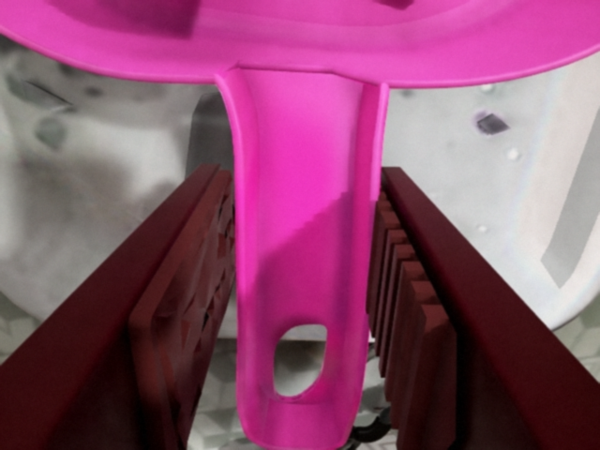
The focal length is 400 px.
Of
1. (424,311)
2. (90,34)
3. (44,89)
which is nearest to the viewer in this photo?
(424,311)

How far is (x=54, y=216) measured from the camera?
13.4 cm

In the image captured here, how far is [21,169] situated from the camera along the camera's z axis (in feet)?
0.41

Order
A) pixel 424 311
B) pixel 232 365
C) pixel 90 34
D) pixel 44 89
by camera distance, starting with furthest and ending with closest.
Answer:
pixel 232 365, pixel 44 89, pixel 90 34, pixel 424 311

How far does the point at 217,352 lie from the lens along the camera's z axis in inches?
6.84

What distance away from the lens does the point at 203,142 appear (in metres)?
0.12

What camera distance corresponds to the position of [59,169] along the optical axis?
130mm

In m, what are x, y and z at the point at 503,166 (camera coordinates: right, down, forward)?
(0.066, -0.019, 0.130)

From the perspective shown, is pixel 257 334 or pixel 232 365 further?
pixel 232 365

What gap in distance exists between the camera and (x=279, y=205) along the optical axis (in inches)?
2.93

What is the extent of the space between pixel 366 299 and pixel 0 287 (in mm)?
130

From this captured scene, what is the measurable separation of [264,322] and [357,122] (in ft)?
0.14

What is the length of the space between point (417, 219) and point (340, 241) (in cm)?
2.6

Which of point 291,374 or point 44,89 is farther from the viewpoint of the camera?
point 291,374

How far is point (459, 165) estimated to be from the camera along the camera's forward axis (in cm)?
13.0

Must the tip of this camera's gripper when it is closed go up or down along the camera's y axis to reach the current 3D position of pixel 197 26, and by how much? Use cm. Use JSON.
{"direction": "up", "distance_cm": 3.9}

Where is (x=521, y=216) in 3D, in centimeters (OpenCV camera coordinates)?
(7.6, -0.3, 13.7)

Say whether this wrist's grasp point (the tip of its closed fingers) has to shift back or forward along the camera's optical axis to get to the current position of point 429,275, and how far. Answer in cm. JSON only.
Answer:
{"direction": "back", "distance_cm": 3.3}

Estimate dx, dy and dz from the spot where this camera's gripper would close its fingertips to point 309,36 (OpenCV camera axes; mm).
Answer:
(2, -37, 3)

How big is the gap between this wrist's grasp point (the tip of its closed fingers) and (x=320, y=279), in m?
0.01

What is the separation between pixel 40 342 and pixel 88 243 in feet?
0.41

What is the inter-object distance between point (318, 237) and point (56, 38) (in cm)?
5.3

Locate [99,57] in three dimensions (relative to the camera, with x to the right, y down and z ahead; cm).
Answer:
(-3.0, -2.5, 6.0)

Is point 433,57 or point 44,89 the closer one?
point 433,57

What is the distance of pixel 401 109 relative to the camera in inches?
4.78

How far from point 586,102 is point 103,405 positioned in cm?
13.9

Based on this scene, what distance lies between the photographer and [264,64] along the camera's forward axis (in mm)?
66
